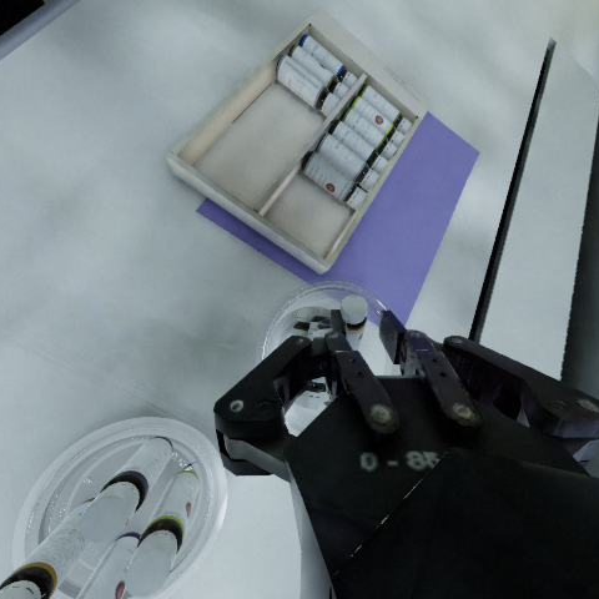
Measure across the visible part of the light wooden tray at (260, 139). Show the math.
Actual size ≈ 18.3 cm
Opposite edges: (239, 82), (372, 200)
Size in pixels = √((372 − 239)² + (200 − 82)²) = 178 px
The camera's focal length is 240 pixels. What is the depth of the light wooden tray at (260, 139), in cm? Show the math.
Depth = focal length × actual size ÷ size in pixels = 240 × 18.3 ÷ 178 = 24.7 cm
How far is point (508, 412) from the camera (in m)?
0.102
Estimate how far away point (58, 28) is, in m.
0.228
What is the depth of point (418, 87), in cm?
35.8
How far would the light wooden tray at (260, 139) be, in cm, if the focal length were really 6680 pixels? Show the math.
Depth = focal length × actual size ÷ size in pixels = 6680 × 18.3 ÷ 178 = 686.8 cm
